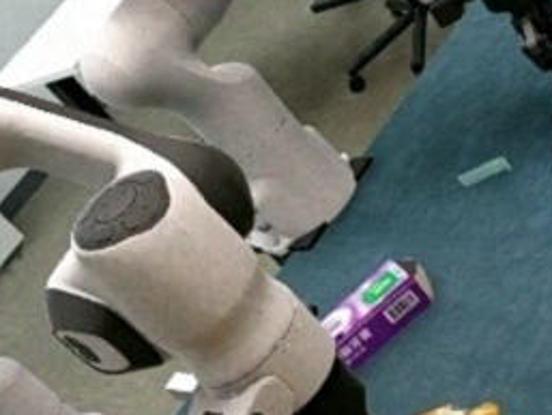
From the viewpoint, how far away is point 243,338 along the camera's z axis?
69.7 centimetres

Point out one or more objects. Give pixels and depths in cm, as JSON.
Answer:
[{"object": "purple carton", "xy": [411, 289], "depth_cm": 119.8}]

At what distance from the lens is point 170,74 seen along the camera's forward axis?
1372mm

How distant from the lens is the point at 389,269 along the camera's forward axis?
123.4 cm

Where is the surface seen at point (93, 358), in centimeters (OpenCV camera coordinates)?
(-12.7, 10.4, 76.3)

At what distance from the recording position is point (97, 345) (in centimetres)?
73.4

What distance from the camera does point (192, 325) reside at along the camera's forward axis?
0.683 m

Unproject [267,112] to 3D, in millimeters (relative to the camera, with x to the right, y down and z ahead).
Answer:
(-11, -122, 1450)

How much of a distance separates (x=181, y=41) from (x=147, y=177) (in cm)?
71.1

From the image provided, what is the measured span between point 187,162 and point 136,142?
5.1 cm

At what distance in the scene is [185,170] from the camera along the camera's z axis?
2.583 feet

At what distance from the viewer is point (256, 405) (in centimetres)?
70.3

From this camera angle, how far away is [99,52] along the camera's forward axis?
1.344 metres
